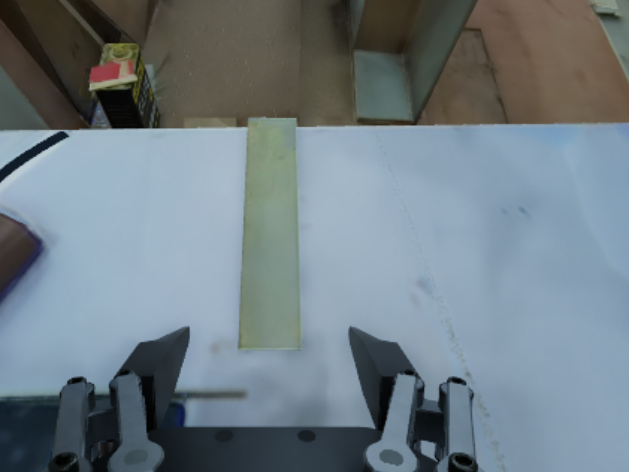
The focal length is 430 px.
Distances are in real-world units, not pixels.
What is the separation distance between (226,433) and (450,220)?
7.61 inches

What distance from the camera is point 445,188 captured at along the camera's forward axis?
0.270 metres

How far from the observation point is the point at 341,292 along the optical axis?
9.19 inches

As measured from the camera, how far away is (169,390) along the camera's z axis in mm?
154

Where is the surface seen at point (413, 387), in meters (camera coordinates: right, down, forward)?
(0.025, 0.040, 0.118)

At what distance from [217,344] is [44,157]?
0.540 ft

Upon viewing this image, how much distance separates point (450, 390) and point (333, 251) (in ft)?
0.435

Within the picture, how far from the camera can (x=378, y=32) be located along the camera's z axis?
4.398 feet

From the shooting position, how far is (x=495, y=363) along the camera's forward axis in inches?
8.83

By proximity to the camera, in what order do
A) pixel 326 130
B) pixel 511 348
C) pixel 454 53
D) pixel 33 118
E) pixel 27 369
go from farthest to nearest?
1. pixel 454 53
2. pixel 33 118
3. pixel 326 130
4. pixel 511 348
5. pixel 27 369

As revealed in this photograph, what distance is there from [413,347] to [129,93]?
97.0 centimetres

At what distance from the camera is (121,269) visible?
0.227 metres

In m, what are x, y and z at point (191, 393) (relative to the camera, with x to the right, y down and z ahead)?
(-0.059, 0.075, 0.203)

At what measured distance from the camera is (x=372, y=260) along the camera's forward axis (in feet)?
0.799

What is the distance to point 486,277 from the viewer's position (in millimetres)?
245

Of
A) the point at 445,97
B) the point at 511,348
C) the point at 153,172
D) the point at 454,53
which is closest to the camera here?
the point at 511,348

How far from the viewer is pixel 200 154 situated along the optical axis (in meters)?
0.266

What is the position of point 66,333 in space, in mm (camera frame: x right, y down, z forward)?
(-126, 50, 209)

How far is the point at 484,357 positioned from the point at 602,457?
61mm

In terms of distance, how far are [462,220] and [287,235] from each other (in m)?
0.103

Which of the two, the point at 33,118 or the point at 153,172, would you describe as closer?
the point at 153,172

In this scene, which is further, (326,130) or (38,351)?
(326,130)

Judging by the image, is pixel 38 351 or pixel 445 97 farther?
pixel 445 97
